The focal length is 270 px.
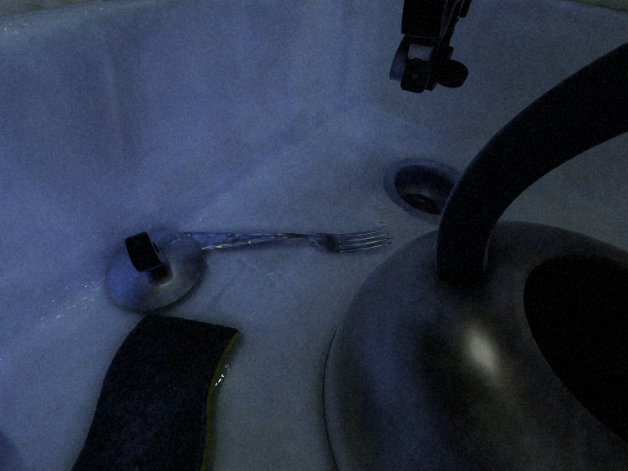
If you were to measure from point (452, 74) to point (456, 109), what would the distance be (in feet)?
0.532

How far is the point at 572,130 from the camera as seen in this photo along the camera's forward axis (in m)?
0.062

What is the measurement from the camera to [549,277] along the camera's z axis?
195 millimetres

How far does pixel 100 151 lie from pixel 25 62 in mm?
61

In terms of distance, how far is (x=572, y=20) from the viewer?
271mm

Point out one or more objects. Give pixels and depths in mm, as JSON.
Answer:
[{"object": "silver fork", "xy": [239, 239], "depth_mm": 257}, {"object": "steel teapot lid", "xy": [177, 266], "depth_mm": 227}]

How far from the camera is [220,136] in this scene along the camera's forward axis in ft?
0.949

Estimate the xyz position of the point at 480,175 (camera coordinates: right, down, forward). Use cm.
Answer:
(4.8, -1.7, 7.9)

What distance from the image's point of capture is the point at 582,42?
0.902 ft

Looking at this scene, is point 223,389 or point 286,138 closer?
point 223,389

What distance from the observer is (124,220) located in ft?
0.795

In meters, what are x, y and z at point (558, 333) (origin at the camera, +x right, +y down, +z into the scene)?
(0.186, 0.074, 0.207)

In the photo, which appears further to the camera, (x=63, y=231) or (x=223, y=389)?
(x=63, y=231)

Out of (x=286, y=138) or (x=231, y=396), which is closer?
(x=231, y=396)

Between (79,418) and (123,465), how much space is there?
5.3 cm

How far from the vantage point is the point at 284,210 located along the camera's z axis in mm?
294

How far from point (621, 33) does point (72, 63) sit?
46.0cm

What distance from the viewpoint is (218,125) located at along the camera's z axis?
28.2 cm
